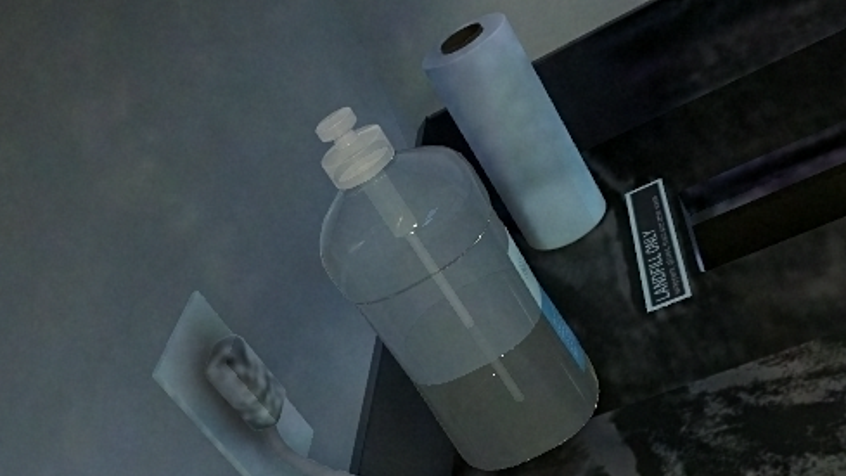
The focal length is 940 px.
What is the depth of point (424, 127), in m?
0.95
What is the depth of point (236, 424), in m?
0.49
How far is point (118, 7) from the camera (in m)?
0.56
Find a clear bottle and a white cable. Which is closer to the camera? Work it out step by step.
Clear bottle: at (393, 225), depth ≈ 56.0 cm
White cable: at (258, 395), depth ≈ 48.9 cm
Depths: 48.9 < 56.0
Answer: white cable
